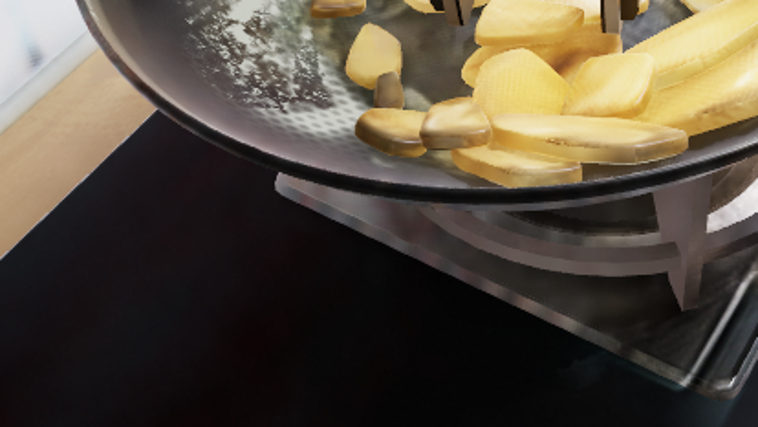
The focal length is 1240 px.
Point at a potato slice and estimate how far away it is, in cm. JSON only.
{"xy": [522, 22], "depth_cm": 48.1}
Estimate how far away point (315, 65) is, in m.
0.480
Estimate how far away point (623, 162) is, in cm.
38.1
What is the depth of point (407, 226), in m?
0.509
